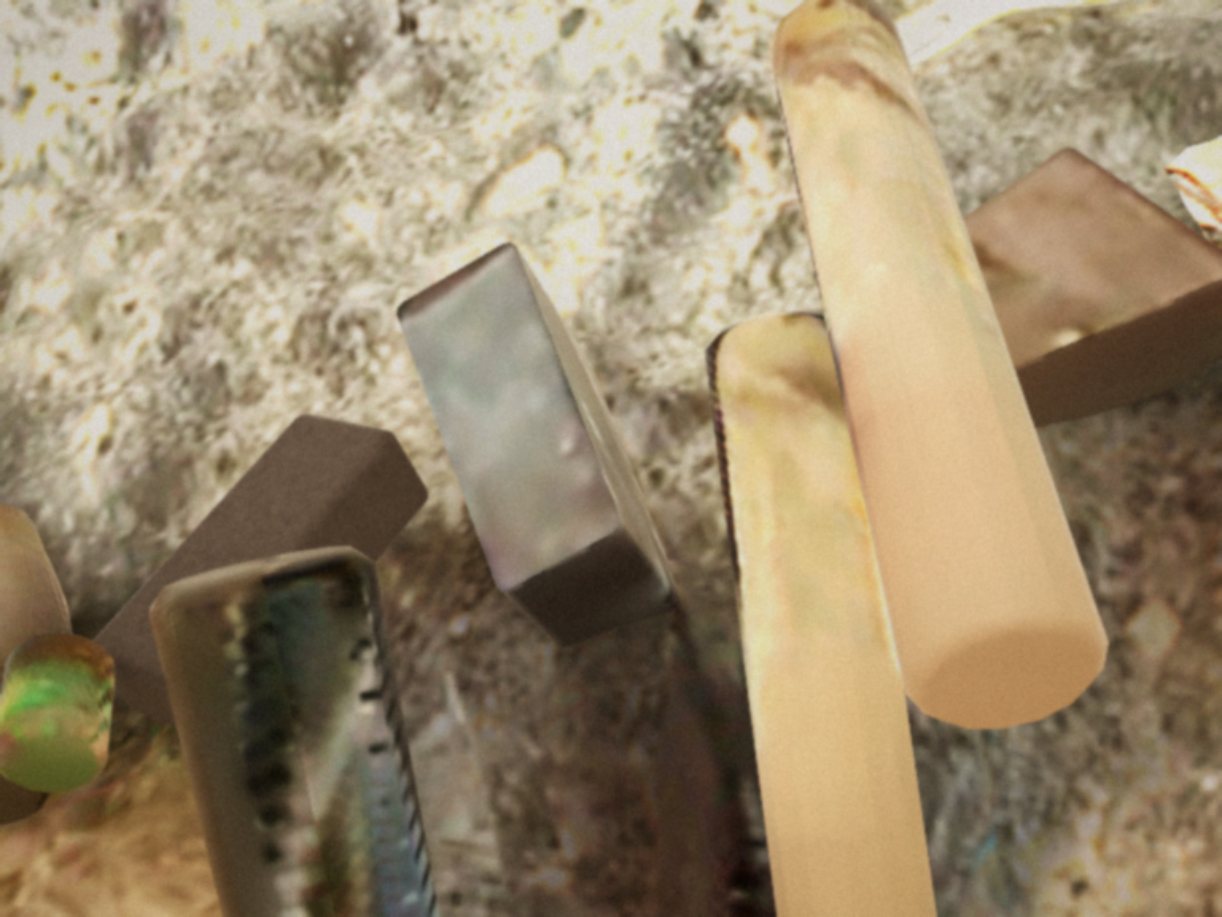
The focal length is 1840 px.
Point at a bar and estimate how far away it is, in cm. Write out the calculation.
Location: (288, 671)
Edges: (186, 767), (405, 727)
Size in the image = √((405 − 186)² + (767 − 727)²) = 223 px
Real size ≈ 5.1 cm
Depth = focal length × real size ÷ size in the image = 1840 × 5.1 ÷ 223 = 42.1 cm
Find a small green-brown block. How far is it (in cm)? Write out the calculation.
Location: (50, 747)
Edges: (57, 632), (57, 792)
Size in the image = 792 − 632 = 160 px
Real size ≈ 4.2 cm
Depth = focal length × real size ÷ size in the image = 1840 × 4.2 ÷ 160 = 48.3 cm
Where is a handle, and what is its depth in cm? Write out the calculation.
Location: (953, 386)
Edges: (840, 387), (1002, 333)
Size in the image = √((1002 − 840)² + (387 − 333)²) = 171 px
Real size ≈ 4.0 cm
Depth = focal length × real size ÷ size in the image = 1840 × 4.0 ÷ 171 = 43.0 cm
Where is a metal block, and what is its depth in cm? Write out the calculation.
Location: (506, 341)
Edges: (463, 266), (605, 631)
Size in the image = √((605 − 463)² + (631 − 266)²) = 392 px
Real size ≈ 10.4 cm
Depth = focal length × real size ÷ size in the image = 1840 × 10.4 ÷ 392 = 48.8 cm
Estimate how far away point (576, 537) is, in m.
0.437
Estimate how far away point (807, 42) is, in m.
0.500
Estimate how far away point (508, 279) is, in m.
0.485
